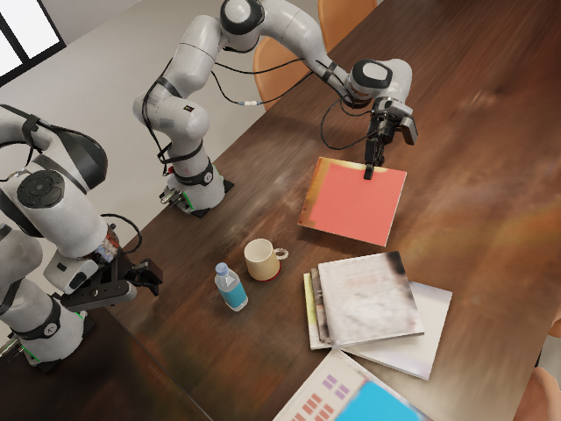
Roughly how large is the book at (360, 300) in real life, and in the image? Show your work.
True span ~ 21.3 cm
Opposite edges: (324, 307), (411, 292)
Span in pixels = sqrt((411 - 324)**2 + (307 - 292)**2) = 88 px
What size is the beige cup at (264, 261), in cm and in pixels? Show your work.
True span ~ 11.2 cm
Opposite edges: (244, 251), (279, 268)
Span in pixels = sqrt((279 - 244)**2 + (268 - 251)**2) = 39 px
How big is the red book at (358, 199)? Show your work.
True span ~ 25.7 cm
Opposite edges: (309, 187), (396, 209)
Span in pixels = sqrt((396 - 309)**2 + (209 - 187)**2) = 90 px
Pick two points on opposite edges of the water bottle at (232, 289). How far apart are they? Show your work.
True span ~ 5.9 cm
Opposite edges: (221, 295), (241, 285)
Span in pixels = sqrt((241 - 221)**2 + (295 - 285)**2) = 22 px
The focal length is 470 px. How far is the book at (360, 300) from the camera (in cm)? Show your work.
Distance = focal length * true span / span in pixels = 470 * 21.3 / 88 = 113.8 cm
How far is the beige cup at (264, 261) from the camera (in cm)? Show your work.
Distance = focal length * true span / span in pixels = 470 * 11.2 / 39 = 135.0 cm
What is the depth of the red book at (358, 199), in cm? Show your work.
Distance = focal length * true span / span in pixels = 470 * 25.7 / 90 = 134.2 cm
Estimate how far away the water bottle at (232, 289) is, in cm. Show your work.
Distance = focal length * true span / span in pixels = 470 * 5.9 / 22 = 126.0 cm
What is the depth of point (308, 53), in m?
1.343
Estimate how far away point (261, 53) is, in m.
2.126
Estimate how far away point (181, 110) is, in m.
1.250
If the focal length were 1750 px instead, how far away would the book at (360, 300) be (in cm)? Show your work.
Distance = focal length * true span / span in pixels = 1750 * 21.3 / 88 = 423.6 cm
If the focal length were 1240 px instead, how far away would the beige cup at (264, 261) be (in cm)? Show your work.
Distance = focal length * true span / span in pixels = 1240 * 11.2 / 39 = 356.1 cm
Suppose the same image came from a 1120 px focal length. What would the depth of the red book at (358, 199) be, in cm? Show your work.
Distance = focal length * true span / span in pixels = 1120 * 25.7 / 90 = 319.8 cm
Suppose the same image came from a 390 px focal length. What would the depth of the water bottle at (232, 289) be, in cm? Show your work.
Distance = focal length * true span / span in pixels = 390 * 5.9 / 22 = 104.6 cm
